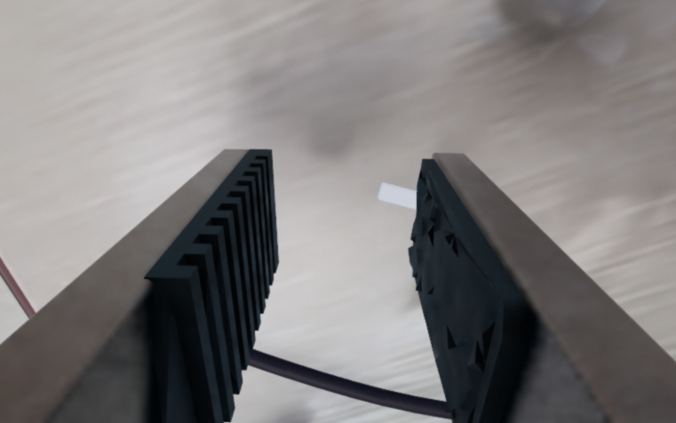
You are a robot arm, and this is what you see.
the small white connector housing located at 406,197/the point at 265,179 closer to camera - The point at 265,179
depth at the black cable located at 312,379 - 5.1 in
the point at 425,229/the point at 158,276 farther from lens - The point at 425,229
